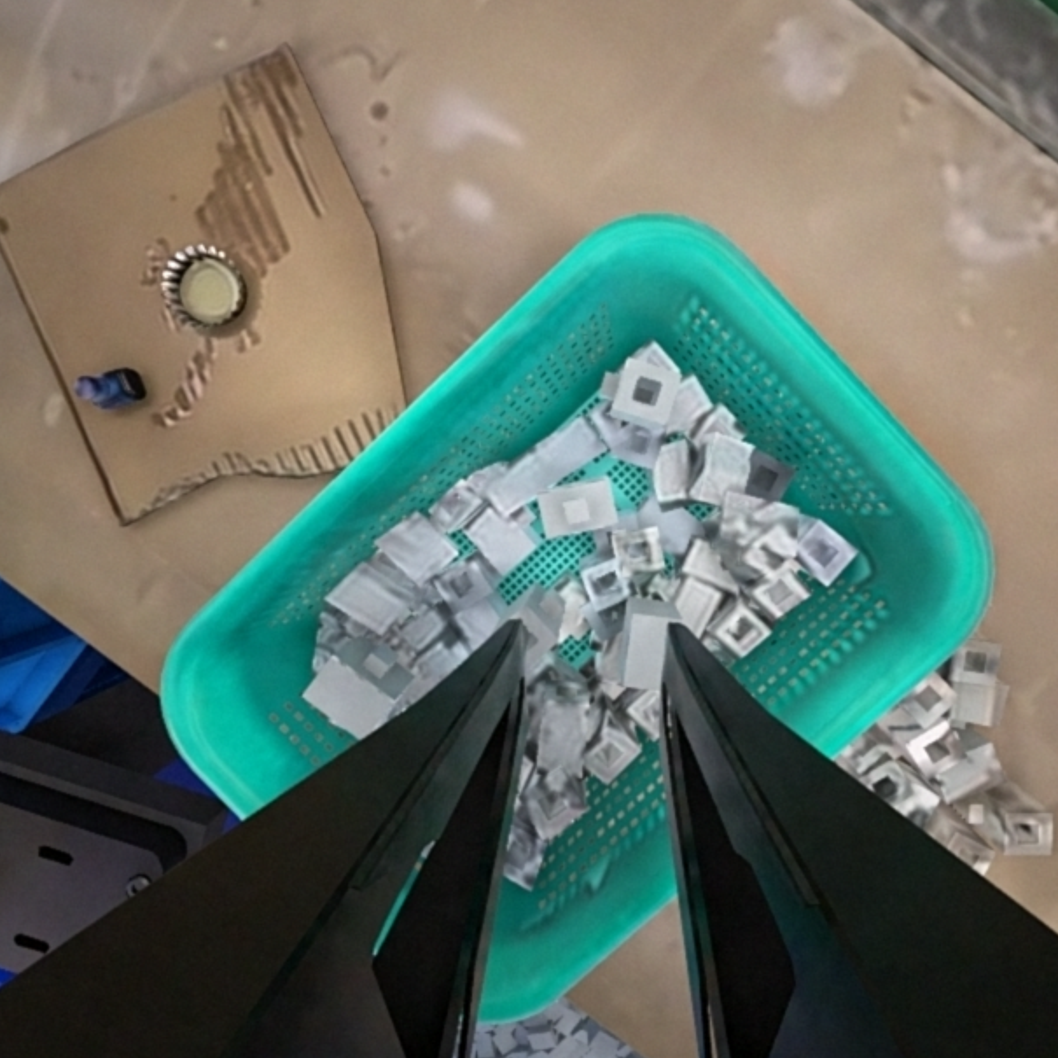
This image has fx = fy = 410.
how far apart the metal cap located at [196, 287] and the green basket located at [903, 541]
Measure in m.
Estimated: 0.276 m.

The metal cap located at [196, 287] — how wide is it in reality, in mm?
It measures about 32 mm.

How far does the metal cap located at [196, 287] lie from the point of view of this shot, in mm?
163 mm.

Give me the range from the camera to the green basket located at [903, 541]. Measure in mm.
Estimated at 128 mm.

